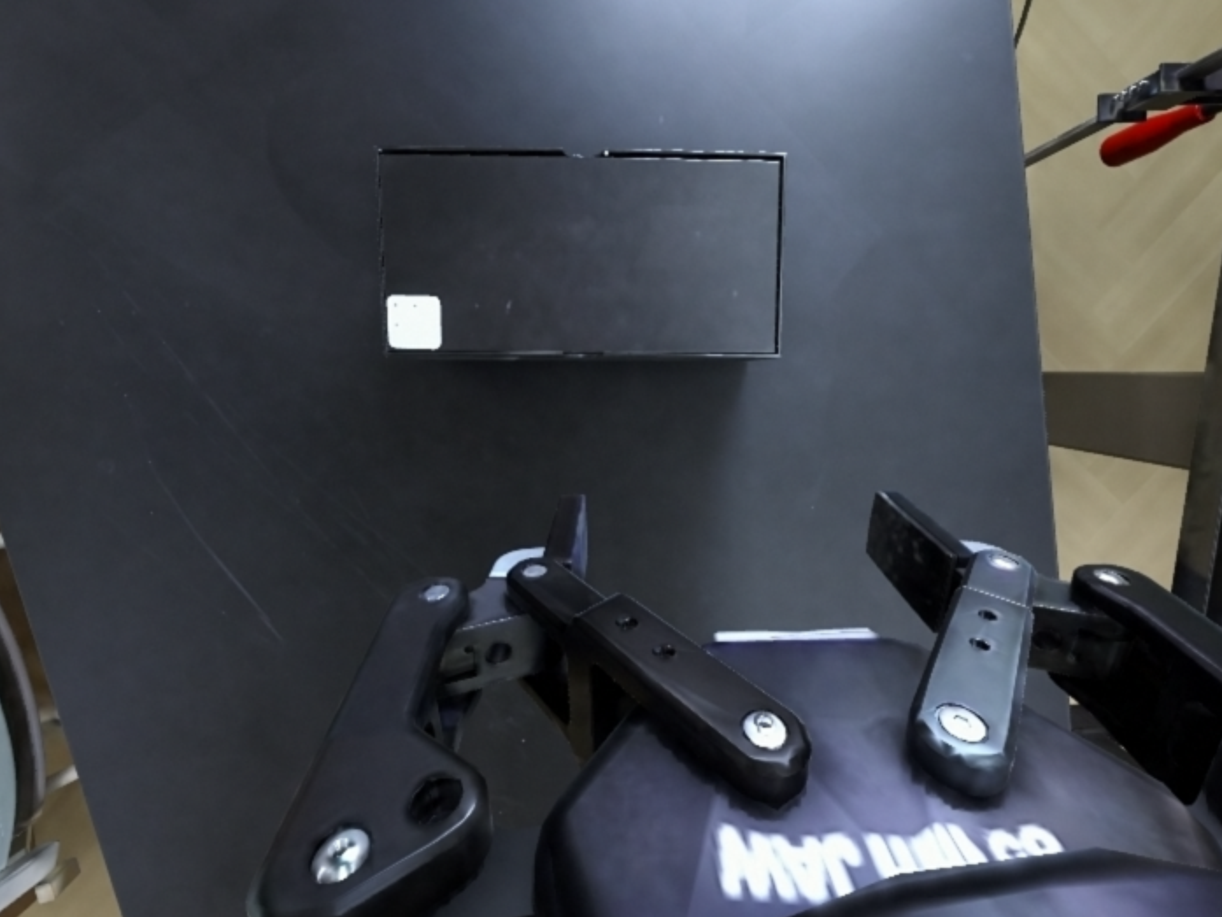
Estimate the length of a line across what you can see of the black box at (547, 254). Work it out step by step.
Actual size ≈ 19.3 cm
Edge pixels: (384, 253), (778, 256)
Size in the image = √((778 - 384)² + (256 - 253)²) = 394 px
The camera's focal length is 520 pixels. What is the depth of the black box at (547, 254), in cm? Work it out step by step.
Depth = focal length · actual size / size in the image = 520 · 19.3 / 394 = 25.5 cm
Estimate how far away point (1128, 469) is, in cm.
112.6
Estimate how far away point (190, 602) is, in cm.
34.5
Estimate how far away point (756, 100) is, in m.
0.323
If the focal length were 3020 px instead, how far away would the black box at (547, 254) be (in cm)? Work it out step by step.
Depth = focal length · actual size / size in the image = 3020 · 19.3 / 394 = 147.9 cm
